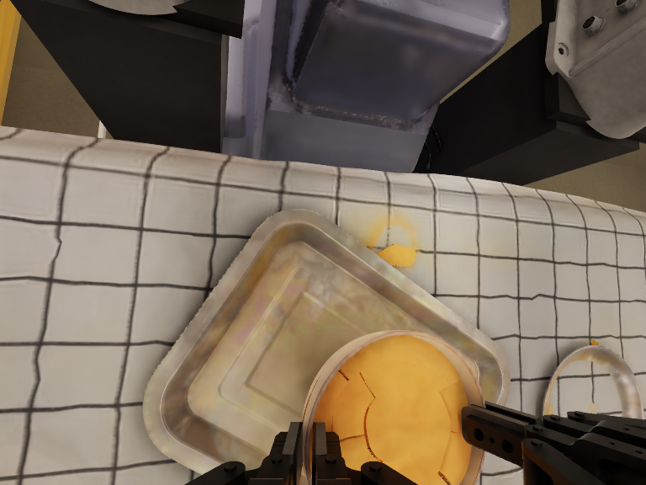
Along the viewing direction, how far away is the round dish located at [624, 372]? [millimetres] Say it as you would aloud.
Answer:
Three hundred forty-one millimetres
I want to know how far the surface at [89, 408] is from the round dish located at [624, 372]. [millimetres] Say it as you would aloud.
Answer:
Four hundred eighty-four millimetres
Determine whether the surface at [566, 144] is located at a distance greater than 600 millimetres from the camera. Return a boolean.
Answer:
False
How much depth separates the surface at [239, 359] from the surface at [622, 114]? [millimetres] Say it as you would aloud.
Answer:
One hundred thirteen millimetres
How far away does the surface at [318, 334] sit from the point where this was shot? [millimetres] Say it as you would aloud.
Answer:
Two hundred fifty-three millimetres
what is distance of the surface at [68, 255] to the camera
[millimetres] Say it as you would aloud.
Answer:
Two hundred twelve millimetres
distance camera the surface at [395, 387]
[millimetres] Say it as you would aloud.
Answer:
Two hundred three millimetres
